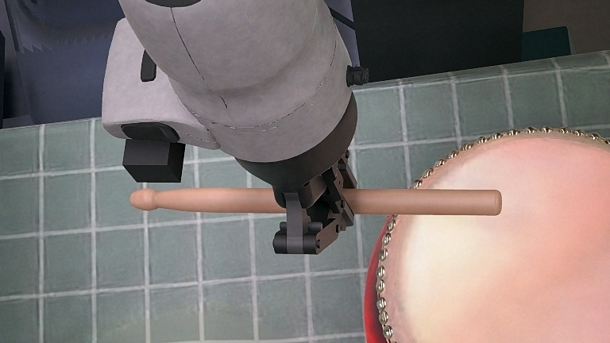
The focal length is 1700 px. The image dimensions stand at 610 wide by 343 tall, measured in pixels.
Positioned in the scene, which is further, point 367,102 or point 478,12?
point 478,12

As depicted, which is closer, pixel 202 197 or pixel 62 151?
pixel 202 197

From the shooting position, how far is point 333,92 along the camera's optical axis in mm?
860

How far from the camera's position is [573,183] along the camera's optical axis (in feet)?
3.608

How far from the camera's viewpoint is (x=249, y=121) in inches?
32.93

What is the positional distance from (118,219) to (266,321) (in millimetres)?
138

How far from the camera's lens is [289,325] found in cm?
121.9

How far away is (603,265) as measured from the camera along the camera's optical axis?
1.078 metres

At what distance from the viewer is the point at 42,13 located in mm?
1465

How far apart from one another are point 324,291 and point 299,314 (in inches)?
0.96

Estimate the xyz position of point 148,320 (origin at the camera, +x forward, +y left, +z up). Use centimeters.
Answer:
(123.0, 11.3, -10.8)

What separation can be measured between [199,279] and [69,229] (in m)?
0.107

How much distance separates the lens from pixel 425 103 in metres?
1.275

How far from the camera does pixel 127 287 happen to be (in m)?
1.241

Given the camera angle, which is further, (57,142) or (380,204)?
(57,142)

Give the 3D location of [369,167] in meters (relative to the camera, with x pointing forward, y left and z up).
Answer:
(1.259, -0.048, 0.003)

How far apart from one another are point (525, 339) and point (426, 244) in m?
0.088
